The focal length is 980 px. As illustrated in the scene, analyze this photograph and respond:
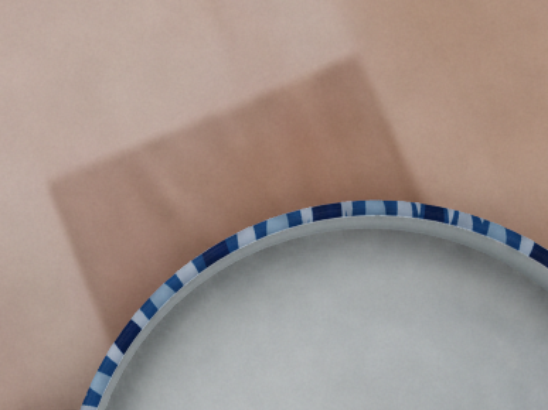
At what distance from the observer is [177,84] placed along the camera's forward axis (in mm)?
137

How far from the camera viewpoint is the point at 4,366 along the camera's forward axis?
126 millimetres

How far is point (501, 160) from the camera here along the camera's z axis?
5.31 inches

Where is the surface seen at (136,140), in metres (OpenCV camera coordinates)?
(-0.019, -0.009, 0.135)

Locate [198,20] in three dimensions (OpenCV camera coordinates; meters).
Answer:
(-0.011, -0.026, 0.140)

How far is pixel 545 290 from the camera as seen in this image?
98 millimetres

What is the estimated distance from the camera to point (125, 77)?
13.8 cm

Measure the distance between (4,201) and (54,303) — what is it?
0.016 meters

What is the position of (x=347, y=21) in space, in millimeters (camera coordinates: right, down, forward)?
(10, -26, 140)

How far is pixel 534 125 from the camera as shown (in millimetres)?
136

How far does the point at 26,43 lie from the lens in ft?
0.455

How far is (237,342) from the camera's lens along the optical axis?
9.7cm

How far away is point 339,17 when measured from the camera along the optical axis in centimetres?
14.0
